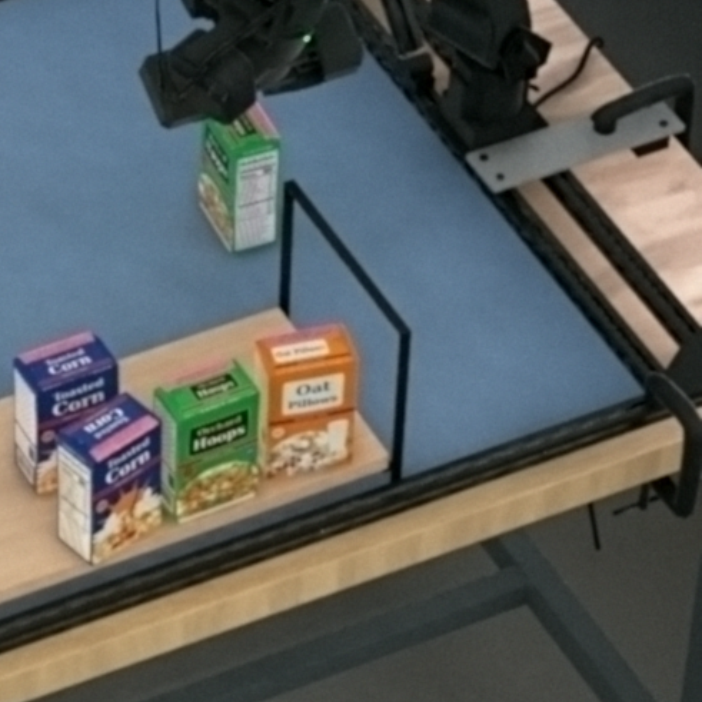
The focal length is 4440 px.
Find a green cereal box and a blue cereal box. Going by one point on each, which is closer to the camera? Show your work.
Green cereal box: pixel (243, 226), depth ≈ 385.0 cm
Blue cereal box: pixel (96, 471), depth ≈ 346.6 cm
Comparison: 346.6 < 385.0
Closer to the camera: blue cereal box
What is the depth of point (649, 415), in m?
3.717
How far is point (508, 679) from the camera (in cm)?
454.0
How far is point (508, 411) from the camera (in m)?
3.735
